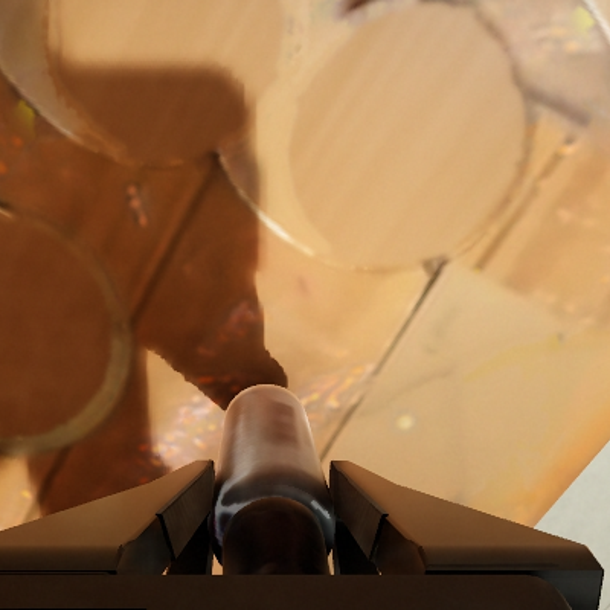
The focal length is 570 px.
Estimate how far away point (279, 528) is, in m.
0.112
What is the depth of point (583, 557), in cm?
6.6
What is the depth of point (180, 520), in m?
0.095
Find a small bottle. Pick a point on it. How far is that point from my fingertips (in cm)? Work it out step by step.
Where the fingertips would meet: at (272, 485), depth ≈ 14.3 cm
Small bottle: at (264, 436), depth ≈ 14.4 cm
Forward = object depth − fingertip depth = 14.4 − 14.3 = 0.1 cm
Right of the fingertips ≈ -0.2 cm
Down from the fingertips ≈ -1.2 cm
Distance = √(forward² + right² + down²) = √(0.1² + (-0.2)² + (-1.2)²) = 1.2 cm
